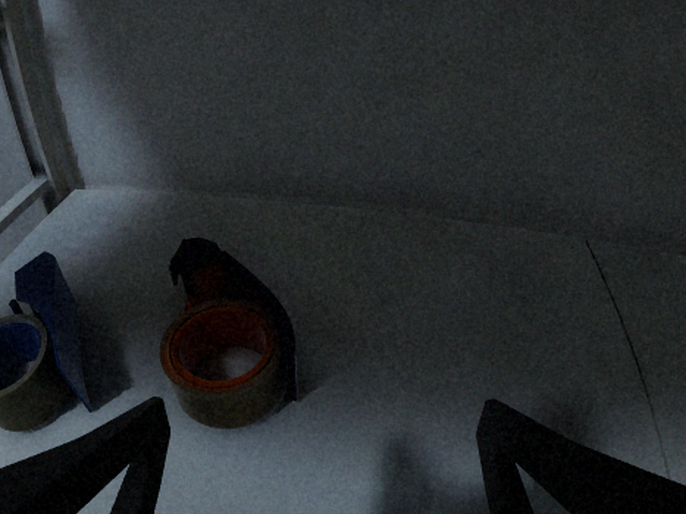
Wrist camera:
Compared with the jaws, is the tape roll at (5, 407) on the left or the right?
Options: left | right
left

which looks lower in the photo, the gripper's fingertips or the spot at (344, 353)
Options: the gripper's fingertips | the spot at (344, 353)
the gripper's fingertips

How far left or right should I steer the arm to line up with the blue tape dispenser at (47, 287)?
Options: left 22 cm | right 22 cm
left 22 cm

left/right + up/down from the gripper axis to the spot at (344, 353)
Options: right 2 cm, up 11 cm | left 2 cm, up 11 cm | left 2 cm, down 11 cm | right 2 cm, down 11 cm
right 2 cm, down 11 cm

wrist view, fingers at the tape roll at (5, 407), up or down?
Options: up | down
down

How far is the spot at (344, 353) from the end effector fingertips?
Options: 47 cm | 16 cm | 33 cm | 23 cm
23 cm

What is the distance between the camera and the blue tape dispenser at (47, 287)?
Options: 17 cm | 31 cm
31 cm

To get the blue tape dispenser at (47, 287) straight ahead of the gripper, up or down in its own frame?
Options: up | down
down

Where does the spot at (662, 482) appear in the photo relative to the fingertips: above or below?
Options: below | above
below

